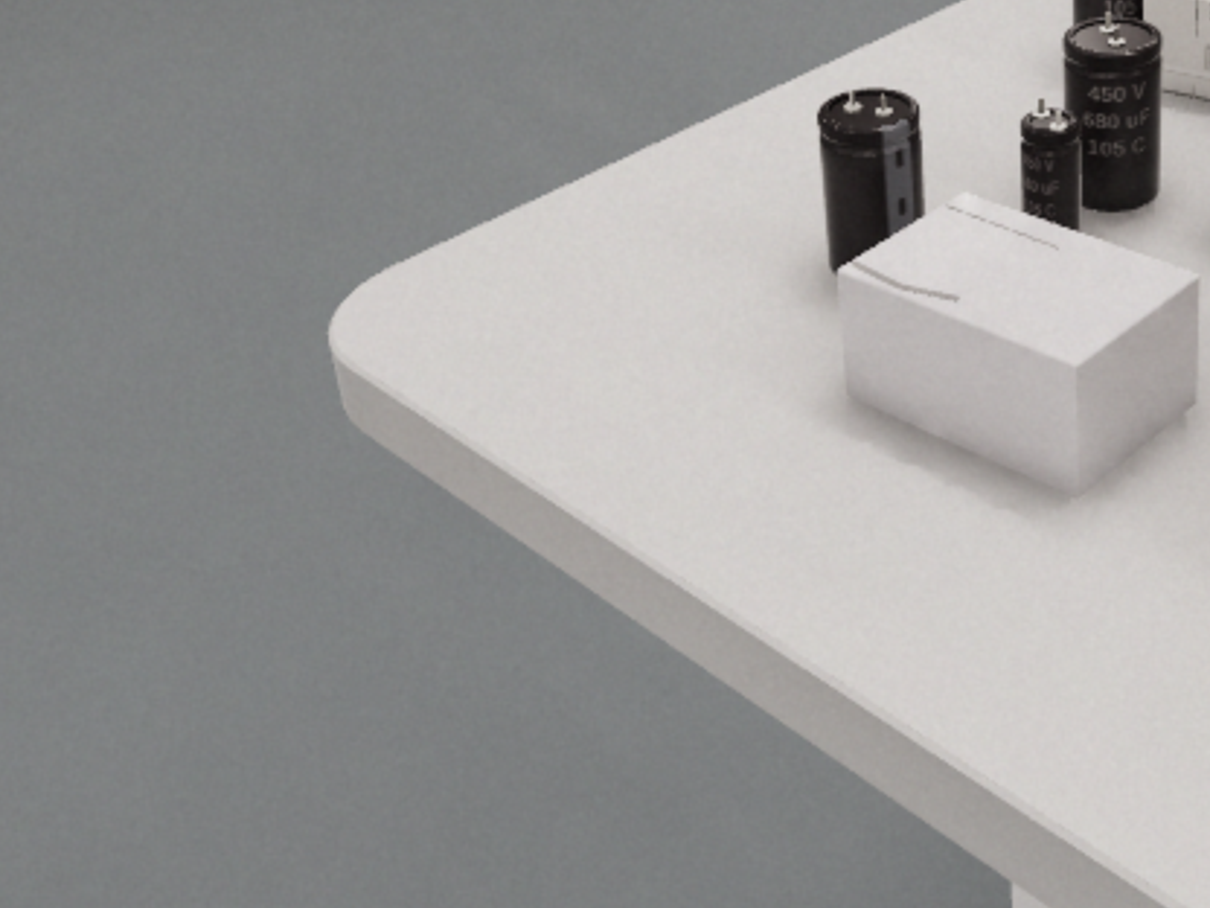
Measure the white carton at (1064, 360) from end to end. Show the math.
Real size ≈ 9.8 cm
Edge pixels: (837, 281), (1192, 405)
Apparent size = √((1192 − 837)² + (405 − 281)²) = 376 px
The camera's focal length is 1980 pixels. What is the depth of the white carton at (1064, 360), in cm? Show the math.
Distance = focal length × real size / apparent size = 1980 × 9.8 / 376 = 51.6 cm
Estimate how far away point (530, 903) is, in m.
1.328
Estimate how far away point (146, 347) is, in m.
2.002
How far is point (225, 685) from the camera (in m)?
1.544
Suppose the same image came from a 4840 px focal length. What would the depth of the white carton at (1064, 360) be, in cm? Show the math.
Distance = focal length × real size / apparent size = 4840 × 9.8 / 376 = 126.1 cm
